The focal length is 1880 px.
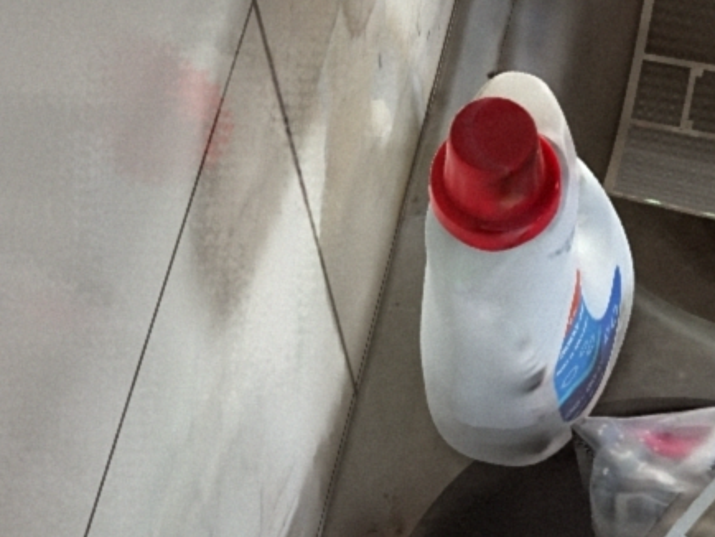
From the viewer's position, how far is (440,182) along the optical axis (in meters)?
0.93

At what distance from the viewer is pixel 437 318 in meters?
0.98

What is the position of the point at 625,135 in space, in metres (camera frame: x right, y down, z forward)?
(0.199, -0.099, 1.397)

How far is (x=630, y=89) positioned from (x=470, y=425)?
419 millimetres

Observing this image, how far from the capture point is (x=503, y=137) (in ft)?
2.90

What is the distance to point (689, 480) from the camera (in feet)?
3.62

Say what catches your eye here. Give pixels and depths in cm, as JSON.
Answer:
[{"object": "white detergent bottle", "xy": [500, 345], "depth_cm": 96.3}]

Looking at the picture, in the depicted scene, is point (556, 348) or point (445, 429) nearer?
point (556, 348)

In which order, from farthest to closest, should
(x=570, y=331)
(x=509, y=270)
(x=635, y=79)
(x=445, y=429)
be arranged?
(x=635, y=79) → (x=445, y=429) → (x=570, y=331) → (x=509, y=270)

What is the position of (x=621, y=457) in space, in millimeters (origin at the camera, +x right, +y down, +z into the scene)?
(154, 109, 1111)

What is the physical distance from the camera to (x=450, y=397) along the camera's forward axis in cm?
105.9

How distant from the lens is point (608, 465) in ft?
3.62

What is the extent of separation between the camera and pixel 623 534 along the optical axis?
3.540 feet

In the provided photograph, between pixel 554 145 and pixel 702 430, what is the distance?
267 mm

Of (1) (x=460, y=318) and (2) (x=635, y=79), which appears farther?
(2) (x=635, y=79)

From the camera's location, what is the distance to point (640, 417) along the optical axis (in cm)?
115.0

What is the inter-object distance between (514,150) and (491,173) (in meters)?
0.02

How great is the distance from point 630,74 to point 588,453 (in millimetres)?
393
